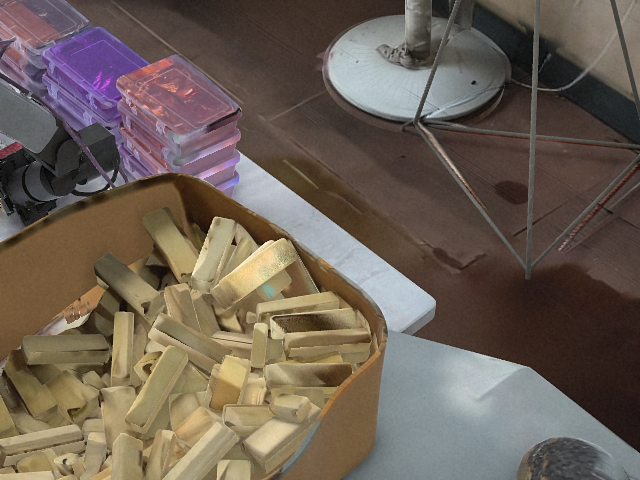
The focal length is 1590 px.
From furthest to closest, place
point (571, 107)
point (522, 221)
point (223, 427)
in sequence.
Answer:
point (571, 107)
point (522, 221)
point (223, 427)

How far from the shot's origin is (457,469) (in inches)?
79.39

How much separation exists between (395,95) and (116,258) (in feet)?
5.35

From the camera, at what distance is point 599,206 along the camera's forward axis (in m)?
3.45

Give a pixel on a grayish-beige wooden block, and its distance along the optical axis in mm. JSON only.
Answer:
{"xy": [75, 344], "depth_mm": 2018}

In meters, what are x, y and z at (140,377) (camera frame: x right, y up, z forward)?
(-0.221, -0.170, 1.960)

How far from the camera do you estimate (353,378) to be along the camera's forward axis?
1.87m

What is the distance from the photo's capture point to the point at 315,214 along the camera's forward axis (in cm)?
235.2

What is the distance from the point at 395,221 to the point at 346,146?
10.22 inches

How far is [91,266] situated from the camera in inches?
83.19

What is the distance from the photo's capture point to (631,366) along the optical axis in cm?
311.5

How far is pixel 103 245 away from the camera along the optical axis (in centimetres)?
211.1

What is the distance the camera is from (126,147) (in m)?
2.37

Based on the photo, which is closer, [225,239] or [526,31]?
[225,239]

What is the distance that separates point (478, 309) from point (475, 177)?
403 millimetres

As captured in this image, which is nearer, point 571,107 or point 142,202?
point 142,202

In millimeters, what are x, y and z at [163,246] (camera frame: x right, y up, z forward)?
(-205, -9, 2078)

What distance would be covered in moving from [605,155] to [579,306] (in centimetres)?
49.0
